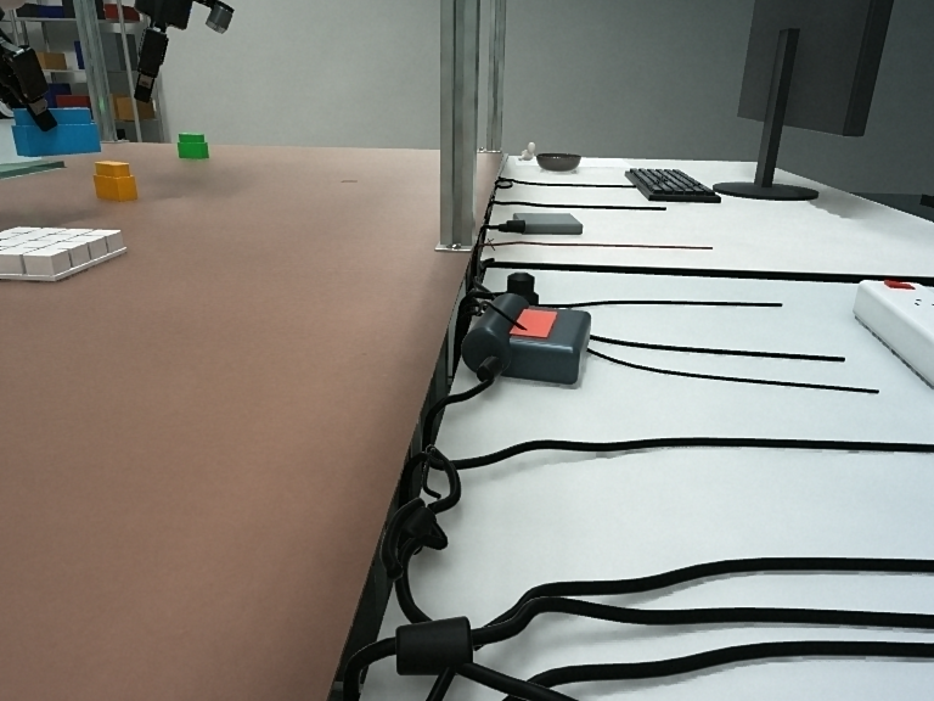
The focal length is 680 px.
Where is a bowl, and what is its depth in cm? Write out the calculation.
Position in the image: (568, 160)
Opposite edges: (537, 162), (580, 162)
Apparent size = 580 - 537 = 43 px
Physical size: about 10.1 cm
Depth = focal length * physical size / apparent size = 680 * 10.1 / 43 = 159.7 cm
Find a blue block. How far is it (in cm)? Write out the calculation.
Position in the image: (63, 135)
Opposite edges: (55, 108), (55, 155)
Apparent size = 155 - 108 = 47 px
Physical size: about 5.9 cm
Depth = focal length * physical size / apparent size = 680 * 5.9 / 47 = 85.4 cm
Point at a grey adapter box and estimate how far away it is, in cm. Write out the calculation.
Position in the image: (547, 345)
Opposite edges: (469, 329), (587, 346)
Apparent size = sqrt((587 - 469)^2 + (346 - 329)^2) = 119 px
Physical size: about 8.7 cm
Depth = focal length * physical size / apparent size = 680 * 8.7 / 119 = 49.7 cm
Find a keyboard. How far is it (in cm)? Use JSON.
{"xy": [657, 190], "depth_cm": 125.5}
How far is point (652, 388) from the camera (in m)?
0.487
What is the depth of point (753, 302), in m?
0.685
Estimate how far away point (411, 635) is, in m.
0.236
